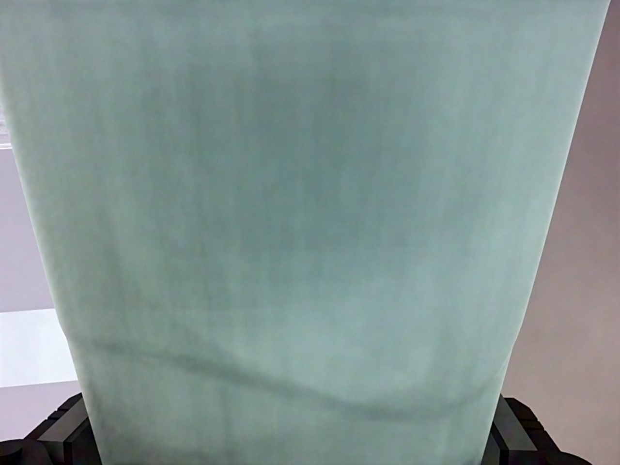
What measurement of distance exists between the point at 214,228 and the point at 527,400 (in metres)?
0.308

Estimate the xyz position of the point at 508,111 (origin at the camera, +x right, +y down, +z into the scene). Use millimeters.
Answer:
(21, -13, 63)

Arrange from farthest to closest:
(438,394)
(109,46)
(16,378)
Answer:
1. (16,378)
2. (438,394)
3. (109,46)

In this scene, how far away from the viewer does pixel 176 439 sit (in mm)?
82

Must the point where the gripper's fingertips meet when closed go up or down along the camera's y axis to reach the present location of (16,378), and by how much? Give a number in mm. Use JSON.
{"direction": "down", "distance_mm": 25}

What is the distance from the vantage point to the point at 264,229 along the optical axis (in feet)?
0.206

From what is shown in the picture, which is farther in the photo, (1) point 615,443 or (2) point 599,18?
(1) point 615,443

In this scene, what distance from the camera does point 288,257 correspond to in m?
0.064

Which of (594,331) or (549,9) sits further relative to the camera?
(594,331)

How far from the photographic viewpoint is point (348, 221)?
63 mm

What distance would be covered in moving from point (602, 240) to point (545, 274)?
0.036m

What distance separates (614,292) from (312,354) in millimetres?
306

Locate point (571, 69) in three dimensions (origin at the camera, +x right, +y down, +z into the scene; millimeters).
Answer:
(29, -18, 69)

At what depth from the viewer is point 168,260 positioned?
2.63 inches

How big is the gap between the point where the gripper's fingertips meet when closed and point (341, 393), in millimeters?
80

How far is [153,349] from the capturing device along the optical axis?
0.245 ft

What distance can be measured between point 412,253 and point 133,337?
0.036 meters

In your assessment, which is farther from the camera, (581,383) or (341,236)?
(581,383)

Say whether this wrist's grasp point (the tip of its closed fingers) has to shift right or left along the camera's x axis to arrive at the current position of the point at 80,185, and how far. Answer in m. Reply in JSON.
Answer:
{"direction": "left", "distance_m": 0.023}

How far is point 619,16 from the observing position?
309mm

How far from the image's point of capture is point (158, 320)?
2.83 inches

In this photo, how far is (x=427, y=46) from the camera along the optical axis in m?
0.056

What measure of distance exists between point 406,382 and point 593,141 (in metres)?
0.283

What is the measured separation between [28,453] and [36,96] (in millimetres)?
67

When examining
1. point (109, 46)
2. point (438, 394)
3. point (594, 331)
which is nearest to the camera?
point (109, 46)

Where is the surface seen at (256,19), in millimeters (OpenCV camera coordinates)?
(-5, -18, 53)

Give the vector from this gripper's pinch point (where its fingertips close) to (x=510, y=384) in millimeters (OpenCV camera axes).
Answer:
(109, 39, 176)
